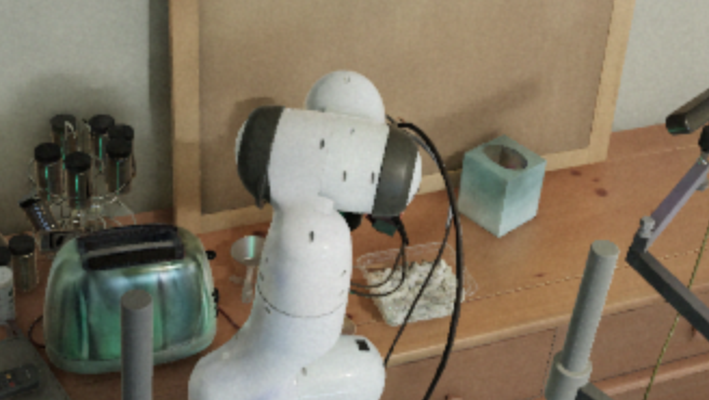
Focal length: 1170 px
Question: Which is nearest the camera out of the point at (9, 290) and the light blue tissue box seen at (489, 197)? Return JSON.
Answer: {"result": "point at (9, 290)"}

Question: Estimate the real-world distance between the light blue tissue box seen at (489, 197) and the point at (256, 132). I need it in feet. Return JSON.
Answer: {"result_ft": 3.1}

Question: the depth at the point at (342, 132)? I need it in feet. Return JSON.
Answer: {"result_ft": 4.4}

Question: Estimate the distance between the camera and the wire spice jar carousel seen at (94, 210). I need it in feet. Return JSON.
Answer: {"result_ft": 6.9}

